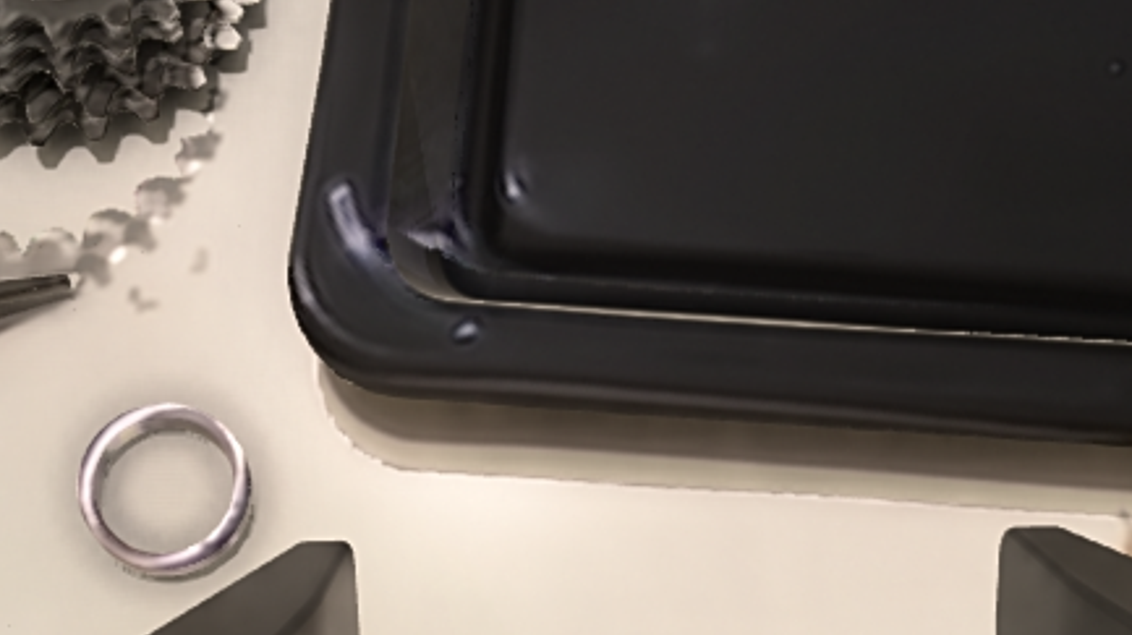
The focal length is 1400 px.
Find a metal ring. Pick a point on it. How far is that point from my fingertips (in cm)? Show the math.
Where the fingertips would meet: at (675, 600), depth ~ 10.9 cm
Metal ring: at (129, 429), depth ~ 30.3 cm
Forward = object depth - fingertip depth = 30.3 - 10.9 = 19.4 cm
Right of the fingertips ~ -9.8 cm
Down from the fingertips ~ 1.6 cm
Distance = sqrt(forward**2 + right**2 + down**2) = sqrt(19.4**2 + (-9.8)**2 + 1.6**2) = 21.8 cm
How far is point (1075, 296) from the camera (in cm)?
31.2
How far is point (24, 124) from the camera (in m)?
0.323
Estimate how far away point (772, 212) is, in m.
0.318
